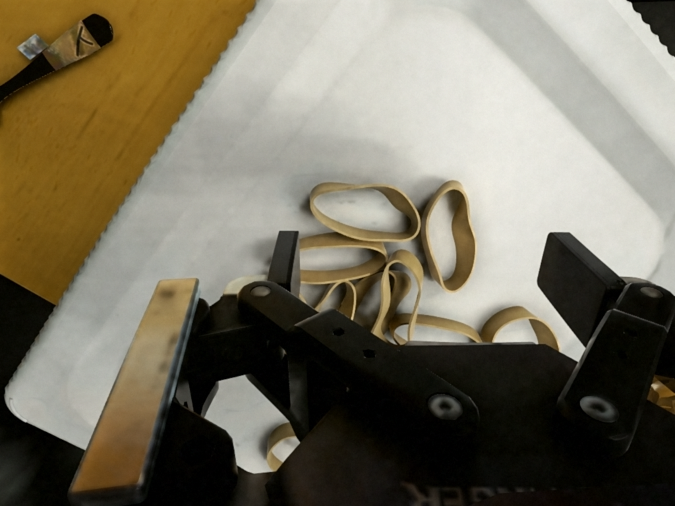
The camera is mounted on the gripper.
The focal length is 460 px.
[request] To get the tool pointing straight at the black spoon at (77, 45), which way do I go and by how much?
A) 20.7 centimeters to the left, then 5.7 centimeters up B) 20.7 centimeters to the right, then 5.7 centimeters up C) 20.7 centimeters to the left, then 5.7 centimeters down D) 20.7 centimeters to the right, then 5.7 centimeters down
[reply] A)
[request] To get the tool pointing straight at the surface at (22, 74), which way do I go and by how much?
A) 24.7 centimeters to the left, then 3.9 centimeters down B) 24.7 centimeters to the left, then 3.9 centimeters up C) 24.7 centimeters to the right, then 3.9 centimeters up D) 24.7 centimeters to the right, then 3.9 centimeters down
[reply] B)
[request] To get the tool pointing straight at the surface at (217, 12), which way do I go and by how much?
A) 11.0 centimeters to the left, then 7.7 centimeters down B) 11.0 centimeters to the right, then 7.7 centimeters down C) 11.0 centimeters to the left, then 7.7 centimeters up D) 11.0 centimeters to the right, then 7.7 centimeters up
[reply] C)
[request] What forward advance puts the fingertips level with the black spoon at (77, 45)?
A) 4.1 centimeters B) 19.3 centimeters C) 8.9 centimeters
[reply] B)
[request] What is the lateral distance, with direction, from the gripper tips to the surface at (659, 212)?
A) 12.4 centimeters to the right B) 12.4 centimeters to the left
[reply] A)
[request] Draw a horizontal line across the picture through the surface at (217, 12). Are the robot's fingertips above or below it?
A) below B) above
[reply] A)
